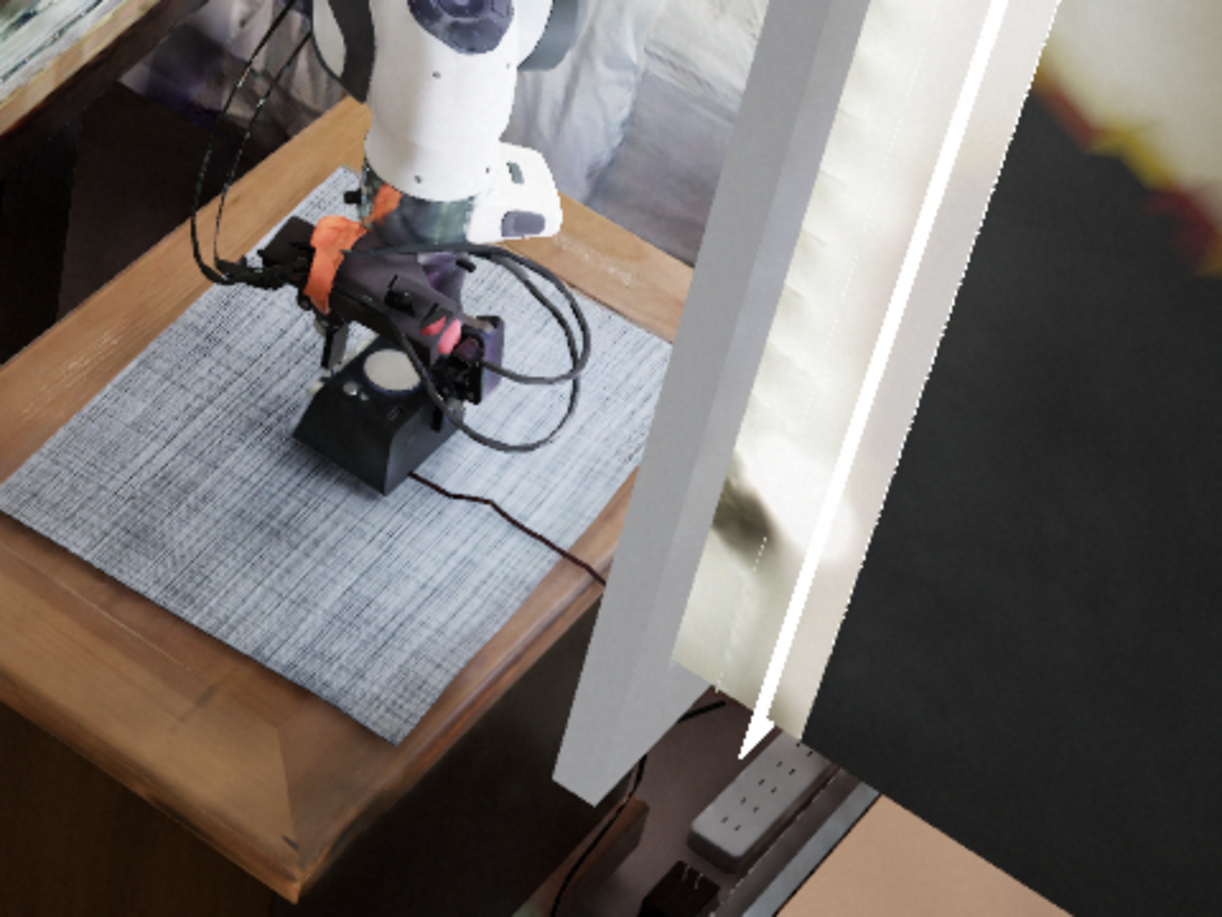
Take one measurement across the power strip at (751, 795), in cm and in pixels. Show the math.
Actual size ≈ 5.6 cm
Edges: (735, 779), (781, 824)
Size in the image = √((781 - 735)² + (824 - 779)²) = 64 px
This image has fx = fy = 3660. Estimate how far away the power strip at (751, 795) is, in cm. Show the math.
Depth = focal length · actual size / size in the image = 3660 · 5.6 / 64 = 320.2 cm
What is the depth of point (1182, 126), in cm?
183.9
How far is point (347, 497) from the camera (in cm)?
249.9
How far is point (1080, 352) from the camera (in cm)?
195.8
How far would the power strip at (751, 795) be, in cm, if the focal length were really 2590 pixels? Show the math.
Depth = focal length · actual size / size in the image = 2590 · 5.6 / 64 = 226.6 cm
